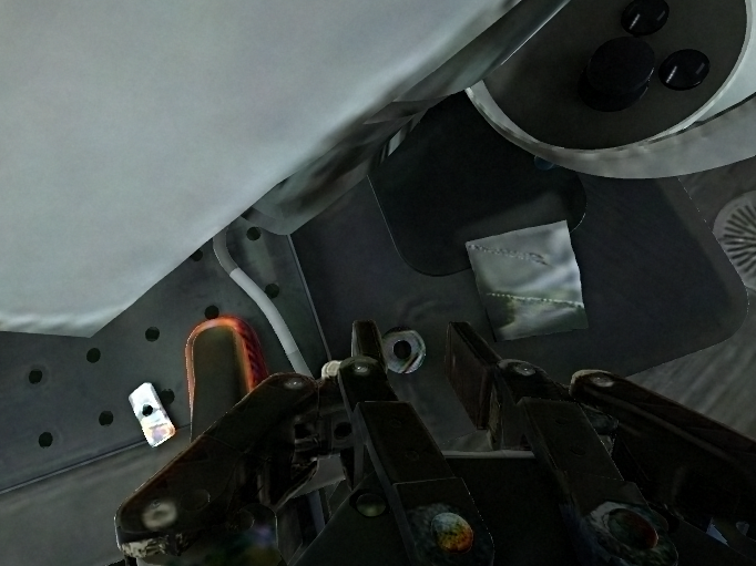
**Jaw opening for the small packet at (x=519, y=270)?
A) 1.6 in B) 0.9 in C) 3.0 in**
A) 1.6 in

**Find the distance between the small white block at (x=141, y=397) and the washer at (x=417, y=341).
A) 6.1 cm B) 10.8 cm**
B) 10.8 cm

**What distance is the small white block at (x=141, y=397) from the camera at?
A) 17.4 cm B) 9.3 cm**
A) 17.4 cm

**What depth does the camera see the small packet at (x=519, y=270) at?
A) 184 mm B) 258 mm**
A) 184 mm

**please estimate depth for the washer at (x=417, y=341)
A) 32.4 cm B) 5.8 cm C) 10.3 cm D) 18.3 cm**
D) 18.3 cm

